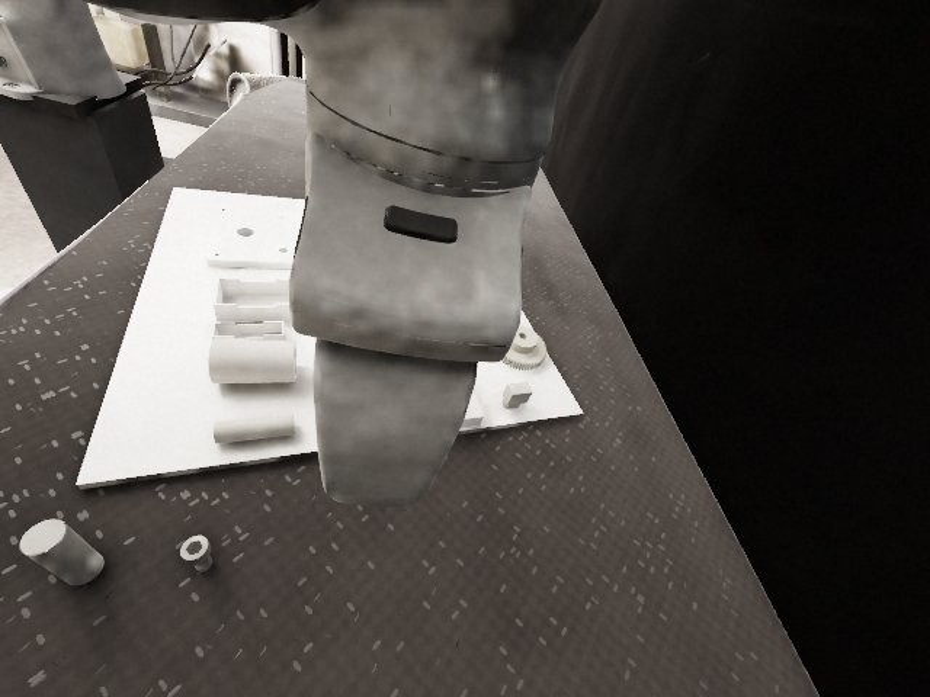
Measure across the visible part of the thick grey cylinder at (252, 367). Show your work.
Actual span ≈ 3.2 cm
Endpoints: (252, 341), (252, 382)
Span in pixels = 382 − 341 = 41 px
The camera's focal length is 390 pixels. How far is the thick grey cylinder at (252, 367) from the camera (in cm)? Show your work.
Depth = focal length × actual span / span in pixels = 390 × 3.2 / 41 = 30.4 cm
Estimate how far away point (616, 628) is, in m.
0.266
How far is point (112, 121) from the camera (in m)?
0.593
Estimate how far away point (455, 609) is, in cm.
25.0
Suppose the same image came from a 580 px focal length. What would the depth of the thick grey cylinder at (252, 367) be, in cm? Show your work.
Depth = focal length × actual span / span in pixels = 580 × 3.2 / 41 = 45.3 cm
